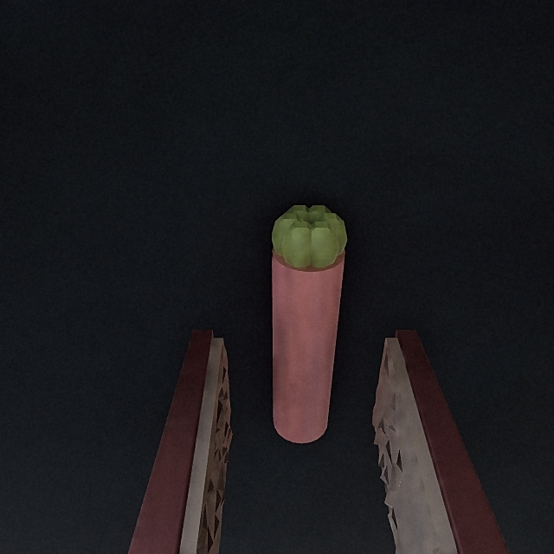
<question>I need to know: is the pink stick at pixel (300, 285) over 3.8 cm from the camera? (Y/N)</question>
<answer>Y.</answer>
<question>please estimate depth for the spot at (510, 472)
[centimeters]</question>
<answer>14.6 cm.</answer>
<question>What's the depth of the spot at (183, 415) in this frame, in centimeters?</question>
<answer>7.8 cm.</answer>
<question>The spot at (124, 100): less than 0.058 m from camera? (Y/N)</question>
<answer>N.</answer>
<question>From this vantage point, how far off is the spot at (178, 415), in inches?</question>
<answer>3.0 in.</answer>
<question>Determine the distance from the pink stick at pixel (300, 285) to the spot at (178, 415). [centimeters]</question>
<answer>3.0 cm.</answer>
